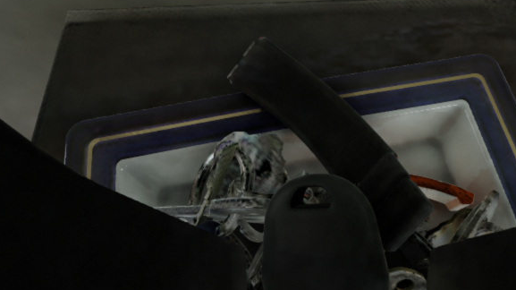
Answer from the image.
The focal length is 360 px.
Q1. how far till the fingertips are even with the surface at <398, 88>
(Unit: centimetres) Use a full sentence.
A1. Moving straight along its axis, the tool tip reaches the level of the surface at <398, 88> after 6.4 centimeters.

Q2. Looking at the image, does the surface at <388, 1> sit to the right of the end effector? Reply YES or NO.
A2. YES

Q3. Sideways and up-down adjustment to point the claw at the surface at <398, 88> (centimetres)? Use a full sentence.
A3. To face the surface at <398, 88> head-on, the hand should translate 2.8 centimeters right and 2.8 centimeters up.

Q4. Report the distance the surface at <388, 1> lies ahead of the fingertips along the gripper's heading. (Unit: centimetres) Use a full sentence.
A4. Only counting the approach direction, the surface at <388, 1> is forward of the fingertip plane by 12.5 centimeters.

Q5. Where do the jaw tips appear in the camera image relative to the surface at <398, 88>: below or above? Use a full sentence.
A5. The jaw tips appear below the surface at <398, 88> in the camera image.

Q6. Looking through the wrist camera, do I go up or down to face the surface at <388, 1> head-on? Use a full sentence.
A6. To face the surface at <388, 1> head-on, the arm should shift in its camera frame up.

